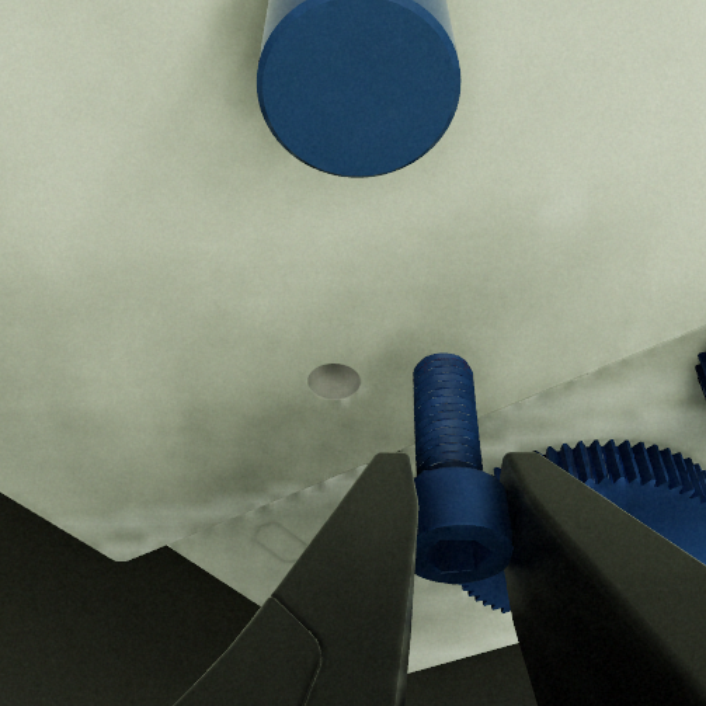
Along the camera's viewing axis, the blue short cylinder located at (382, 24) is 62 millimeters out.
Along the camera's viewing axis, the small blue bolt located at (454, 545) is 98 millimeters out.
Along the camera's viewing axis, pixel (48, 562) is 223 millimeters out.
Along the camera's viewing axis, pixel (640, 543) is 73 millimeters out.
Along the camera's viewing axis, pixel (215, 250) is 122 millimeters out.
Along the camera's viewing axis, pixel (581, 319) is 132 millimeters out.
